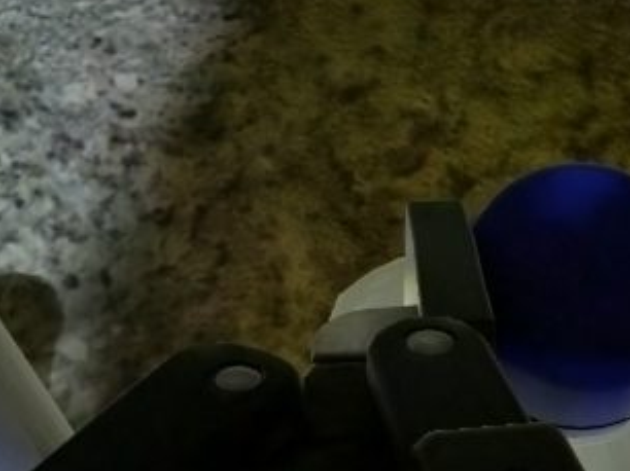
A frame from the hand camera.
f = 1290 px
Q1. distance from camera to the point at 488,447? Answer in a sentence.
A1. It's 3.9 in away.

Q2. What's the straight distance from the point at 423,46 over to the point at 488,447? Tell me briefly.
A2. Somewhere around 13.5 in.

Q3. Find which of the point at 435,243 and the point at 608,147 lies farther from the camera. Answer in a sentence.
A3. That would be the point at 608,147.

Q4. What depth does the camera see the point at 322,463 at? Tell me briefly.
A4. Maybe 4.6 in.

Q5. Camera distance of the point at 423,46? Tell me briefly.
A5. 16.9 in.

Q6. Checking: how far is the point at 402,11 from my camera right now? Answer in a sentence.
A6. The depth is 17.2 in.

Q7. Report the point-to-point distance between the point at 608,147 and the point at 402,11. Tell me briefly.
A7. 3.3 in or so.

